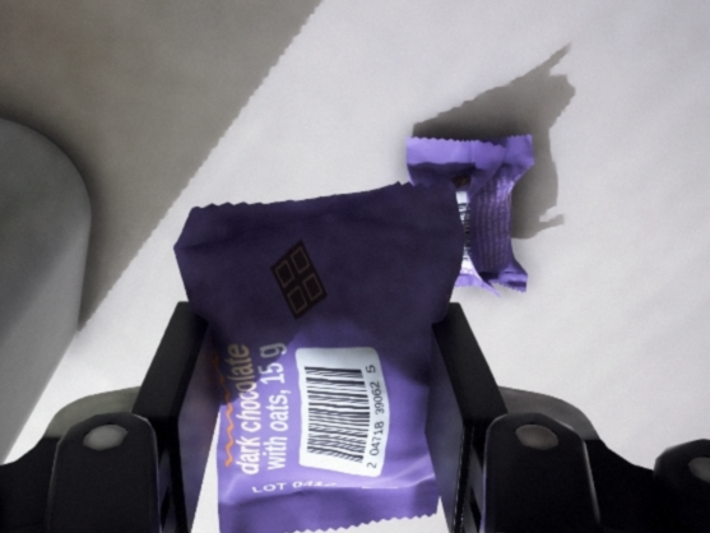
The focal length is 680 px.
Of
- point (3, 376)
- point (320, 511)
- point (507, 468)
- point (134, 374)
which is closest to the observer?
point (507, 468)

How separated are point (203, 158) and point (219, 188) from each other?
0.54 inches

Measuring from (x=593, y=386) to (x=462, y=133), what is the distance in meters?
0.146

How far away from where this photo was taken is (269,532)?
142 millimetres

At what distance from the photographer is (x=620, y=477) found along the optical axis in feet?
0.286

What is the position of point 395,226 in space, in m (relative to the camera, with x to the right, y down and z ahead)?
(0.007, -0.007, 0.121)

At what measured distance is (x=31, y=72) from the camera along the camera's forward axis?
0.827ft

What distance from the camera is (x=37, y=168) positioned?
240 millimetres

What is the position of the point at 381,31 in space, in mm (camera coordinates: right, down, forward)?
(10, -87, 254)

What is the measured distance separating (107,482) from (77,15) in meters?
0.219

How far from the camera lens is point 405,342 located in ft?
0.381

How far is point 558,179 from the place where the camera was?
11.25 inches

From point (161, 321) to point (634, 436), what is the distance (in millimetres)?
240

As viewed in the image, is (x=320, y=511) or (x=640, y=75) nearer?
(x=320, y=511)

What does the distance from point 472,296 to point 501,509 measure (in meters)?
0.239

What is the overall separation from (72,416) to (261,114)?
0.189 metres

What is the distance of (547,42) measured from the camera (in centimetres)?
26.0

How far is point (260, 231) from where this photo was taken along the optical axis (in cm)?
11.7

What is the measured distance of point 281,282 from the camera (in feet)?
0.379

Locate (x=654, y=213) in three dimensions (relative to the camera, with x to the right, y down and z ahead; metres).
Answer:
(0.126, -0.022, 0.296)

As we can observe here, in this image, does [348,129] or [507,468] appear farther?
[348,129]

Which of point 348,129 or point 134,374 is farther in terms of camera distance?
point 134,374

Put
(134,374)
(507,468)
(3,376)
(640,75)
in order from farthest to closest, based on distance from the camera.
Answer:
(134,374)
(640,75)
(3,376)
(507,468)
